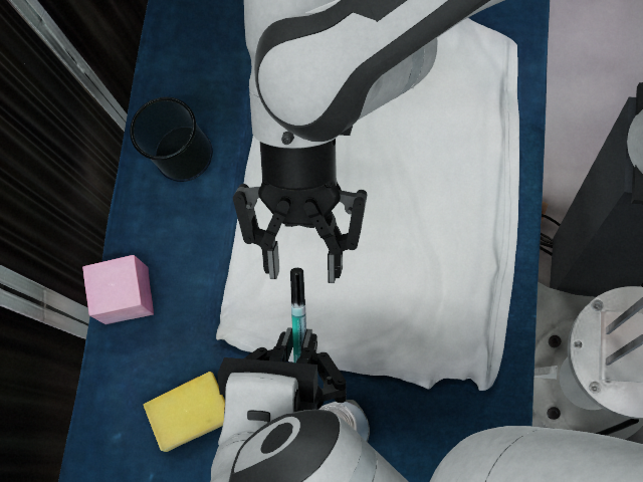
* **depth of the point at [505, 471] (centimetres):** 44.8
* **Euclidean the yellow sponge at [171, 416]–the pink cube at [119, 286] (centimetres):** 18.2
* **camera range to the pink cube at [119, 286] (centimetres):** 111.1
